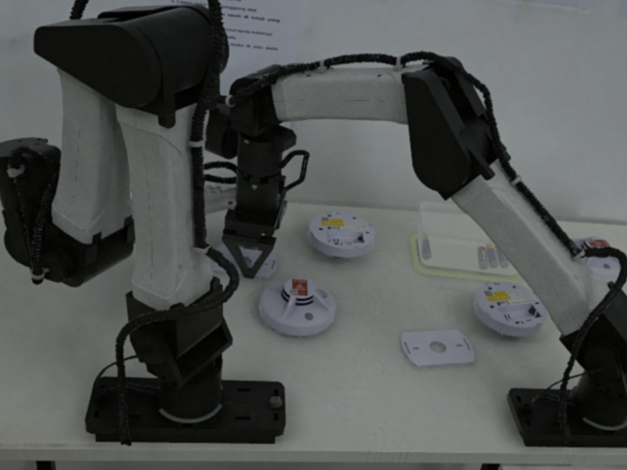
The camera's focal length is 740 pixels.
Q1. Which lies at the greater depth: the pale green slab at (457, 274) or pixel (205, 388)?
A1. The pale green slab at (457, 274).

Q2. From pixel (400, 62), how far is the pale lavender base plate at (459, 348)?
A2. 37.4 centimetres.

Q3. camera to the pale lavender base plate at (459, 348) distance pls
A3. 93.1 centimetres.

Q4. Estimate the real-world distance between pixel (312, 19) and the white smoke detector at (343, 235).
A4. 31.3 centimetres.

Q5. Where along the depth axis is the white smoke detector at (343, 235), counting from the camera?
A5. 106.9 centimetres.

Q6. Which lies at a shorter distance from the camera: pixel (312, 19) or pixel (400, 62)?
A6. Pixel (400, 62).

